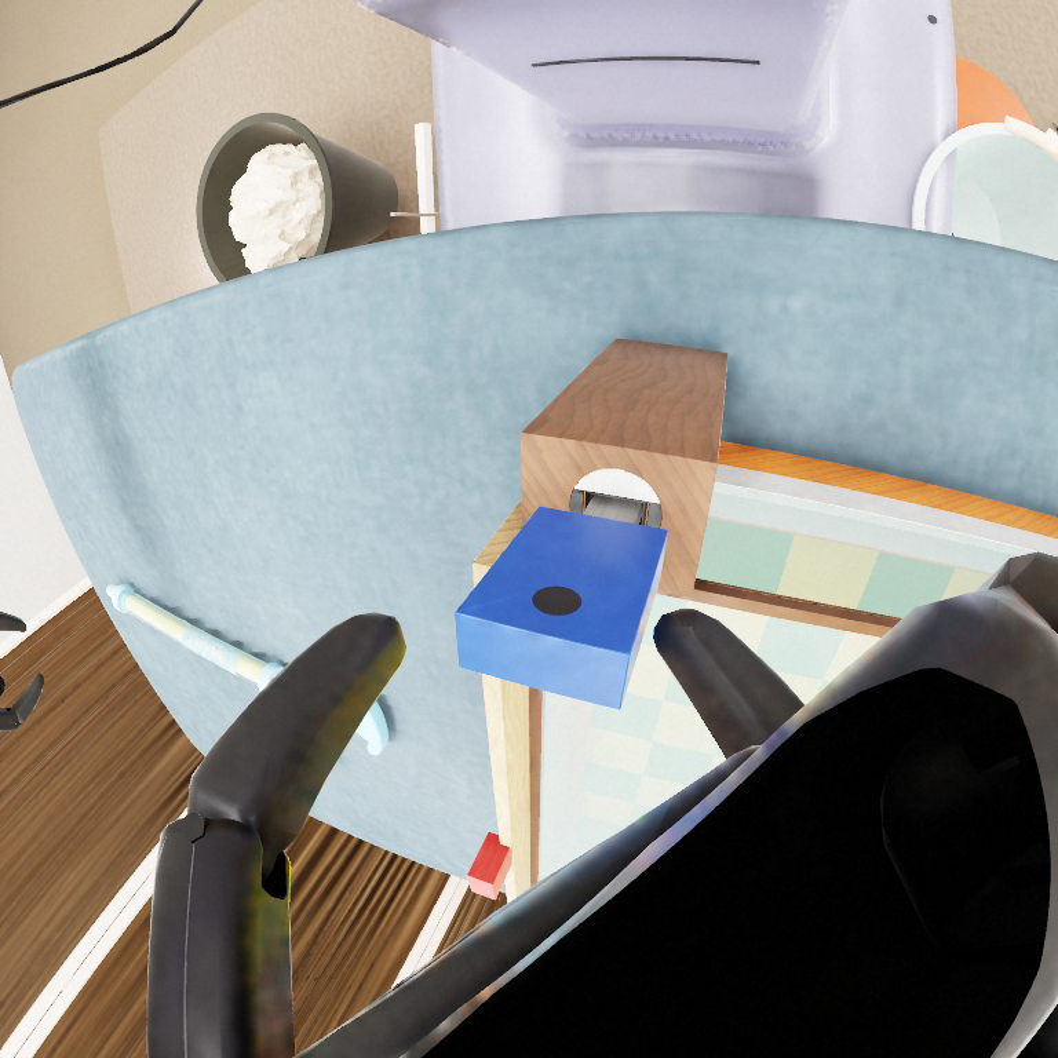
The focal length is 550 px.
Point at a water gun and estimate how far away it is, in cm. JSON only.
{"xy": [219, 652], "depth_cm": 45.9}
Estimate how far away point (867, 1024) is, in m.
0.013
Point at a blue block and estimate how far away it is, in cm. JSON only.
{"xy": [529, 621], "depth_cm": 8.3}
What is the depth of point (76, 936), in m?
0.546
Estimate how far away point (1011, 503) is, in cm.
17.7
